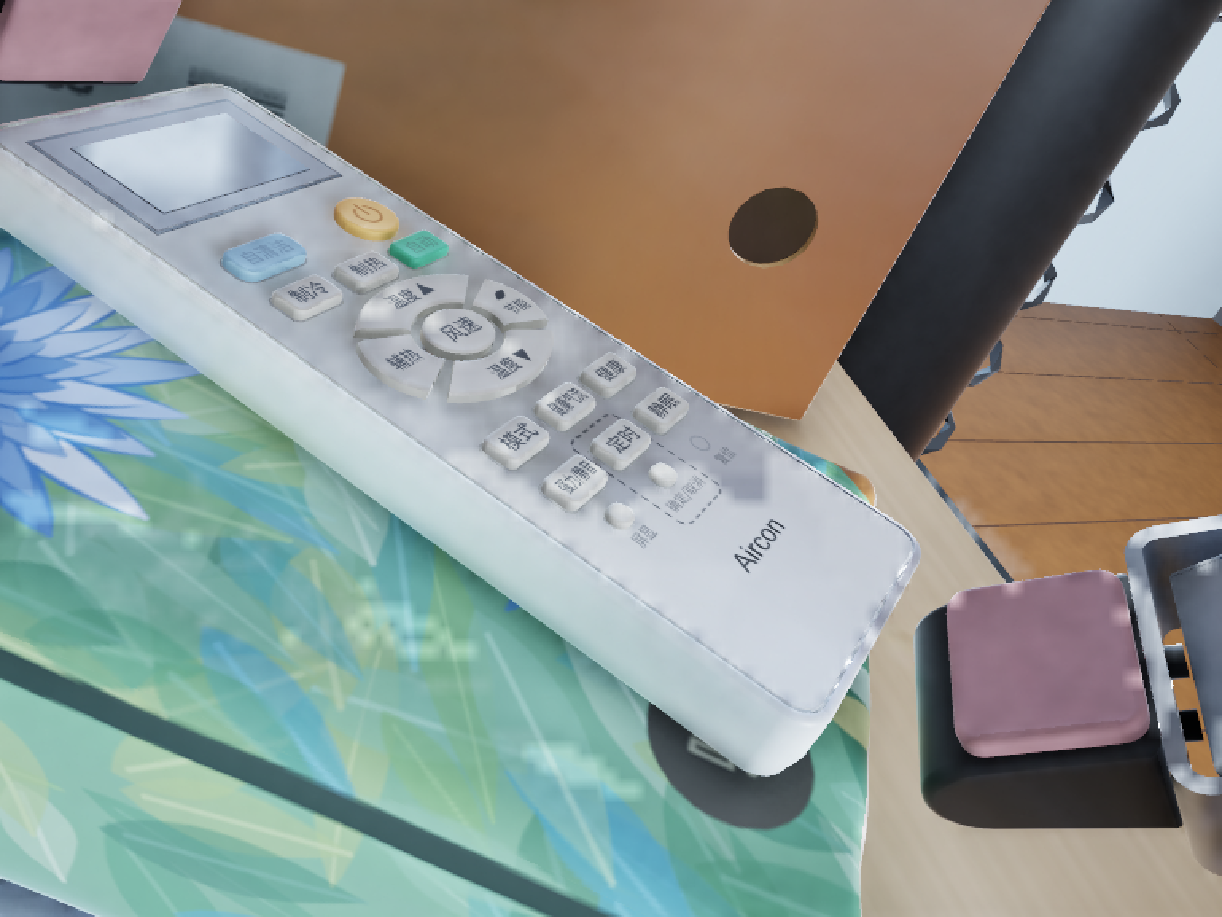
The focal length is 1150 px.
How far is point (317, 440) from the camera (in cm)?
14.4
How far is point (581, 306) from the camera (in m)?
0.27
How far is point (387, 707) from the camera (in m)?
0.12
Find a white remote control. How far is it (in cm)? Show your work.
Position in the image: (148, 212)
Edge pixels: (28, 118), (858, 671)
Span in pixels = √((858 − 28)² + (671 − 118)²) = 997 px
Real span ≈ 13.4 cm
Depth = focal length × real span / span in pixels = 1150 × 13.4 / 997 = 15.5 cm
